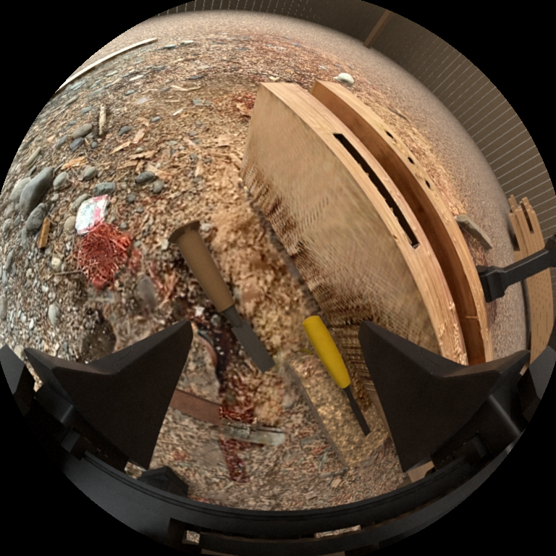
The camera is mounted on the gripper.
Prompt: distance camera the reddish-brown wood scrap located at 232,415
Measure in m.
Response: roughly 0.231 meters

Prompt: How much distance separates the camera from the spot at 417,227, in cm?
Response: roughly 12.7 centimeters

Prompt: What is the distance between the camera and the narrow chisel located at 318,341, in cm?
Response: roughly 22.4 centimeters

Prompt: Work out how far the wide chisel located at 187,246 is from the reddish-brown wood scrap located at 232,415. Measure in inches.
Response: roughly 9.5 inches

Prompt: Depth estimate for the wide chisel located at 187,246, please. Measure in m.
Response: roughly 0.235 meters

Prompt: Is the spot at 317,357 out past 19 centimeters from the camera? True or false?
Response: true

